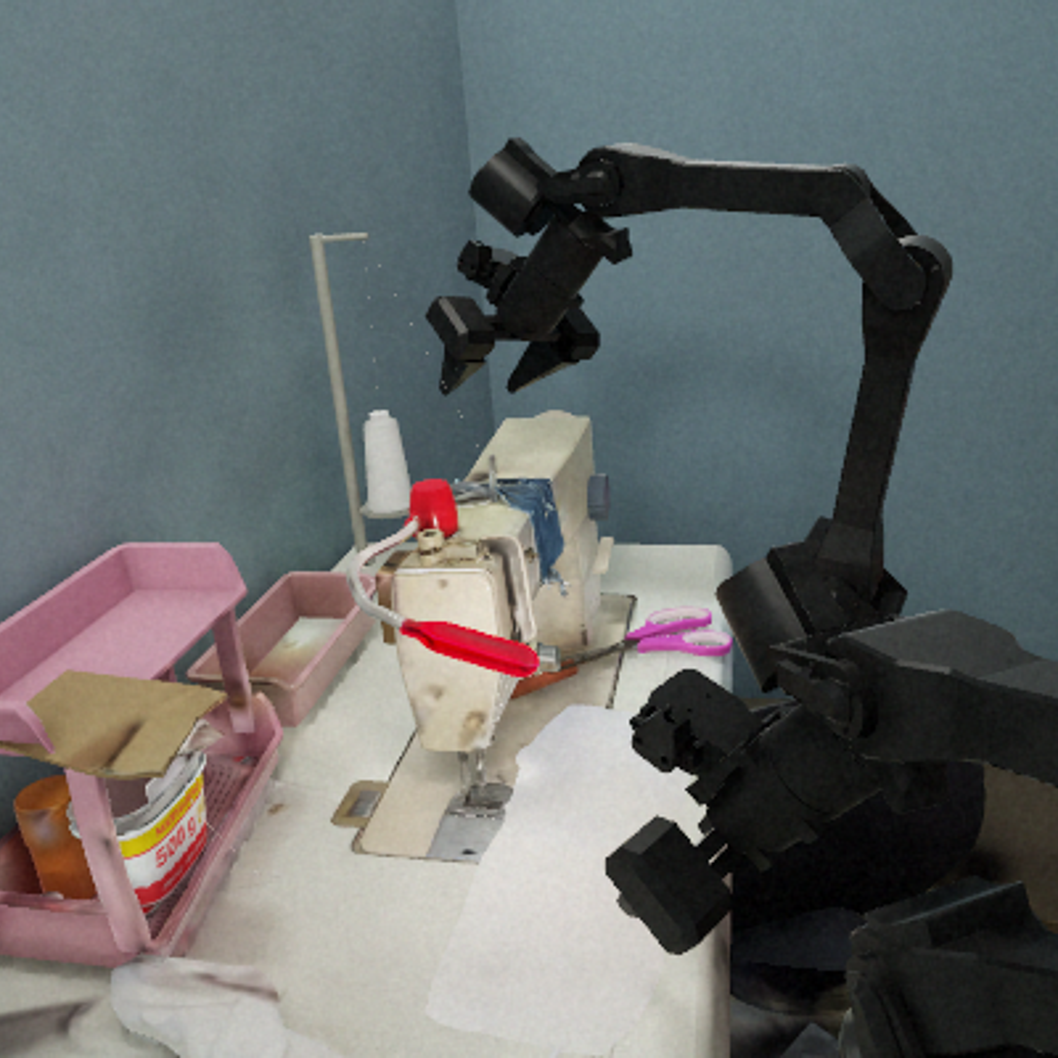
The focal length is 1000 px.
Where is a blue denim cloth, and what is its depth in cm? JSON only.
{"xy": [543, 517], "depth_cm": 87.6}
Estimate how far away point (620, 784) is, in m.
0.838
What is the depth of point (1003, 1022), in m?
0.416
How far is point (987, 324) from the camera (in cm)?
192.7
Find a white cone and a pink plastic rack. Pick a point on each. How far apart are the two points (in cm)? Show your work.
White cone: pixel (387, 456), depth ~ 125.8 cm
Pink plastic rack: pixel (133, 607), depth ~ 84.7 cm
Offset across the image ~ 23.2 cm
Depth offset = 125.8 - 84.7 = 41.1 cm
Total distance = sqrt(offset across the image**2 + depth offset**2) = sqrt(23.2**2 + 41.1**2) = 47.2 cm
